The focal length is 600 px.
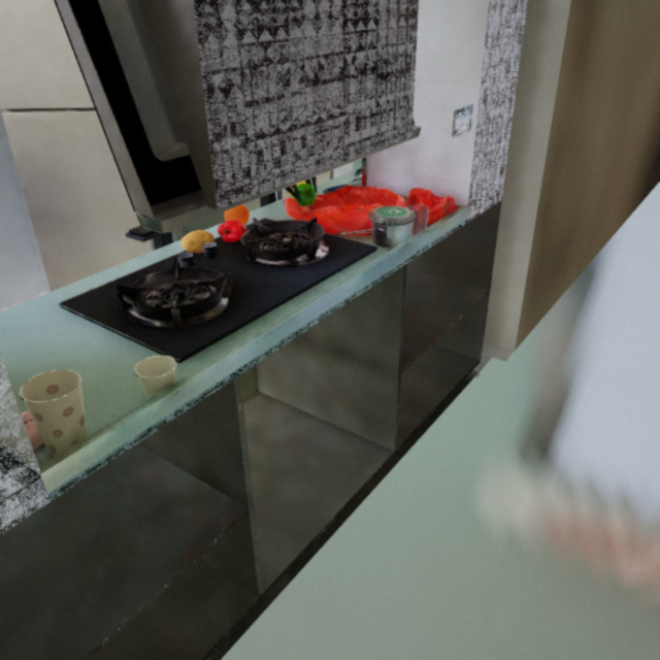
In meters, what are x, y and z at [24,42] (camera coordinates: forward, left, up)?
(2.450, 1.246, 1.171)

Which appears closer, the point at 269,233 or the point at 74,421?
the point at 74,421

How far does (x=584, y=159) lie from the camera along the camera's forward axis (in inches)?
109.14

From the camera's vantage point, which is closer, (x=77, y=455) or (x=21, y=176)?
(x=77, y=455)

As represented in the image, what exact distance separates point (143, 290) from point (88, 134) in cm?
156.9

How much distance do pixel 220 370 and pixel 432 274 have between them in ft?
4.922

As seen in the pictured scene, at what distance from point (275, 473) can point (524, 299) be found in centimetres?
135.5

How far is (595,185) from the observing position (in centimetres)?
310.8

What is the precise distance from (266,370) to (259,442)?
0.303 m

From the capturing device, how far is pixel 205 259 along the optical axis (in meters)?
1.685

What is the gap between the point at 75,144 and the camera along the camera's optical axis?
265.2 centimetres

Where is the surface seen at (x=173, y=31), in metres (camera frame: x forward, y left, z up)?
(0.939, 0.244, 0.467)

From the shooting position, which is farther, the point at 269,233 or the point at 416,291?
the point at 416,291

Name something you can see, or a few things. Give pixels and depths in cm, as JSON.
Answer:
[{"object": "tan toy potato", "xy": [198, 237], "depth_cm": 169.1}, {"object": "tall spotted paper cup", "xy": [60, 404], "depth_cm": 93.9}, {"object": "pan stand", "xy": [279, 255], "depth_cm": 162.1}, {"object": "short cream paper cup", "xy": [156, 371], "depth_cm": 114.9}, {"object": "steel lunch tin", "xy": [393, 223], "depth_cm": 170.6}]

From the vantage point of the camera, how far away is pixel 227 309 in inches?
55.86

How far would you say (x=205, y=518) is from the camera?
1.379 metres

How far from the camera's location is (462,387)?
2.487 metres

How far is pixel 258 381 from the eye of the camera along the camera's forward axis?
2339 millimetres
